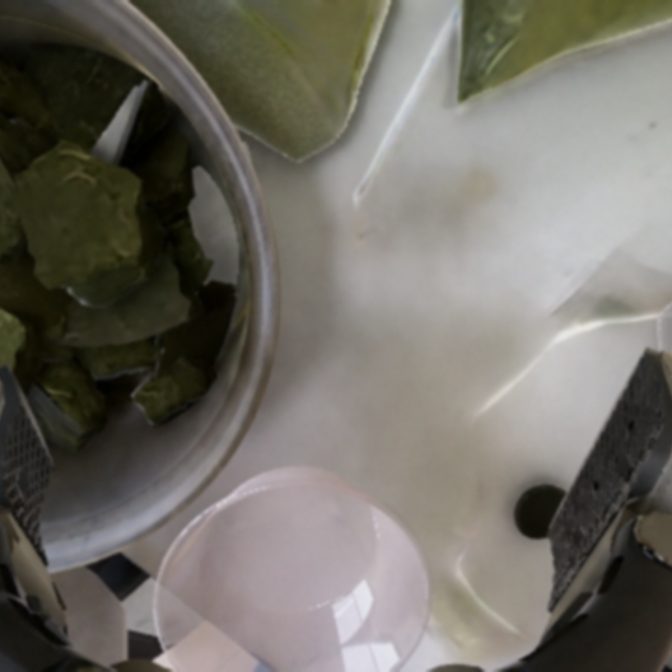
Only counting the approach direction, point (665, 42) is forward of the fingertip plane by 10.4 inches.
The gripper's remaining advance to be level with point (193, 146) is 7.9 inches.
The left/right displacement of point (665, 42) relative to the tool tip is 7.5 inches to the right.
The TCP must translate sideways to align with point (99, 654), by 7.0 inches to the left.
The remaining forward travel before the fingers are even with point (99, 654) is 1.9 inches.
From the hand's current position, point (193, 146) is to the left.
